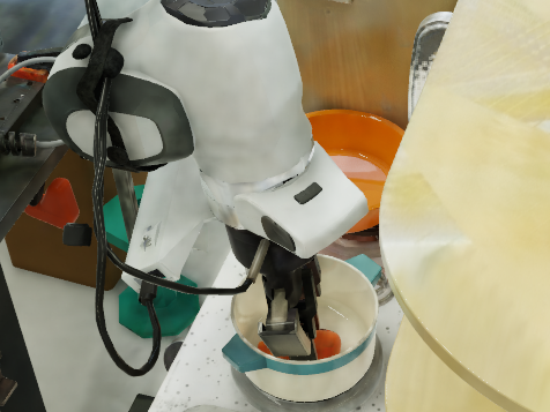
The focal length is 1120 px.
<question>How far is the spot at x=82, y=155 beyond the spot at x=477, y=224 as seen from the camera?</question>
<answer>286mm</answer>
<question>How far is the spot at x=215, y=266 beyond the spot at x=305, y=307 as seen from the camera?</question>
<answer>975mm</answer>
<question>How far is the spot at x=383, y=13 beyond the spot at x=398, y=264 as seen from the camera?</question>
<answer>575mm</answer>
